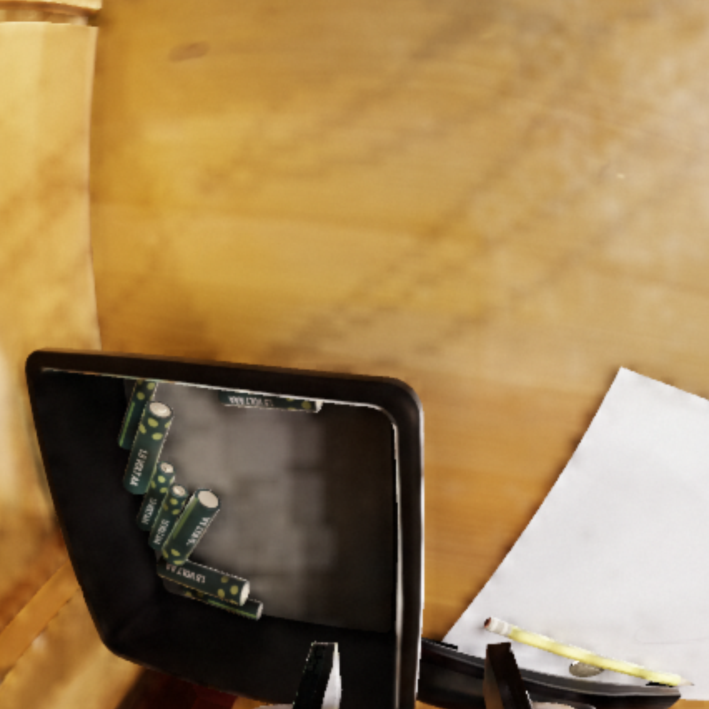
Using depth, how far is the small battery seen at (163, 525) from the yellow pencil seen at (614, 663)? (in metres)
~0.270 meters
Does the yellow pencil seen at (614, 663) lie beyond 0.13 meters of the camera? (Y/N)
Y
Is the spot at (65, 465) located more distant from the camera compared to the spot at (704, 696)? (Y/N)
N
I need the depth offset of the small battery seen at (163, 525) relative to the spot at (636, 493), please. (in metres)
~0.042 meters
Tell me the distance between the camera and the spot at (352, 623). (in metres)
~0.222 meters
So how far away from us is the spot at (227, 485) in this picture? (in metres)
~0.217 meters
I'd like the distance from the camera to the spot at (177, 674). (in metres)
~0.199 meters
